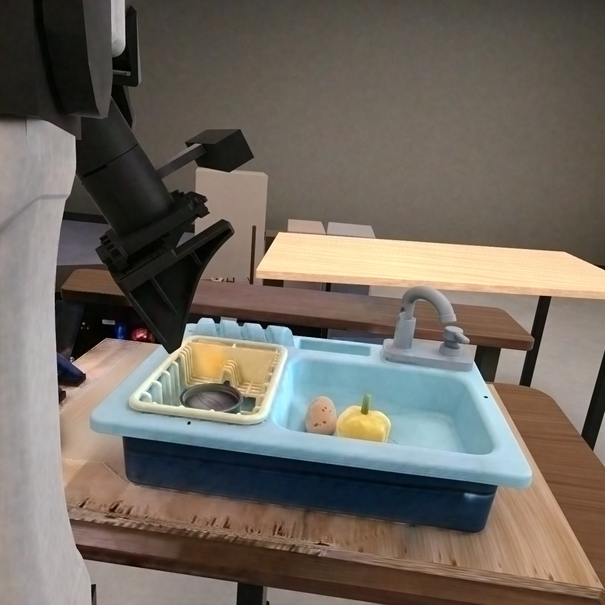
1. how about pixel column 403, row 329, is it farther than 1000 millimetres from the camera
No.
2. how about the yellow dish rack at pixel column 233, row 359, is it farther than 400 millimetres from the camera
Yes.
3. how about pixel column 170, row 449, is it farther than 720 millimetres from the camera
No.
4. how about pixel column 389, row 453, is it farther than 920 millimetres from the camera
No.
